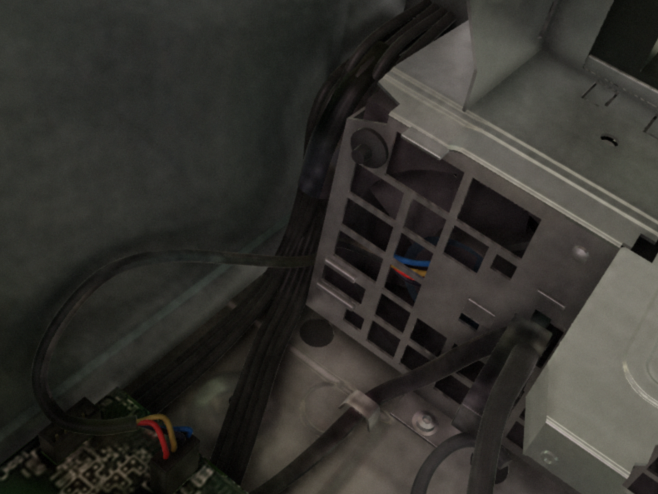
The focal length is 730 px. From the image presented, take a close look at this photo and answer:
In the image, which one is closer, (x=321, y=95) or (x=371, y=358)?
(x=321, y=95)

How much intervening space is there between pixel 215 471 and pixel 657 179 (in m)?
0.14

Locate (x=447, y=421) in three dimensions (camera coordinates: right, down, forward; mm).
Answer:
(37, 55, 230)

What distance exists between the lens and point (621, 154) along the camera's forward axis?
7.10 inches

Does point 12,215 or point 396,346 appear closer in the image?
point 12,215

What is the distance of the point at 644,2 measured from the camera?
186 mm

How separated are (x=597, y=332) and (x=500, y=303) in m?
0.05

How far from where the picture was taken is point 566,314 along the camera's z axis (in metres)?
0.18

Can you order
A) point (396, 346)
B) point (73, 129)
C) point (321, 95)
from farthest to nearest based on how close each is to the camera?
point (396, 346) → point (321, 95) → point (73, 129)

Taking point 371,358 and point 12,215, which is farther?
point 371,358

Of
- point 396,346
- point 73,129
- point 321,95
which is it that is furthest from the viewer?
point 396,346

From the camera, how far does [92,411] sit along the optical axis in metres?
0.20

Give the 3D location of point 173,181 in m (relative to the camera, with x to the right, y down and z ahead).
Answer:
(-0.038, -0.016, 0.186)

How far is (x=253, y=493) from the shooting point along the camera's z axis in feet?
0.67

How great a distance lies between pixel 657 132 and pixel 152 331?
0.502 feet

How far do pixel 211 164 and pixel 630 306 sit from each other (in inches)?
4.35

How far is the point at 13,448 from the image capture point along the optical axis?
195 mm

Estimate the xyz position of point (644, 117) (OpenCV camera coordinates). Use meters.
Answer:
(0.087, -0.036, 0.194)

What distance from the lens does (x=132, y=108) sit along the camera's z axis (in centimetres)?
15.8

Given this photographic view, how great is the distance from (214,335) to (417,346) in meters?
0.06

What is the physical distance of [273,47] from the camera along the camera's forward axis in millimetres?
188

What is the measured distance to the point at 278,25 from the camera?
0.18m

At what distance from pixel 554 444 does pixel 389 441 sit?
0.10m
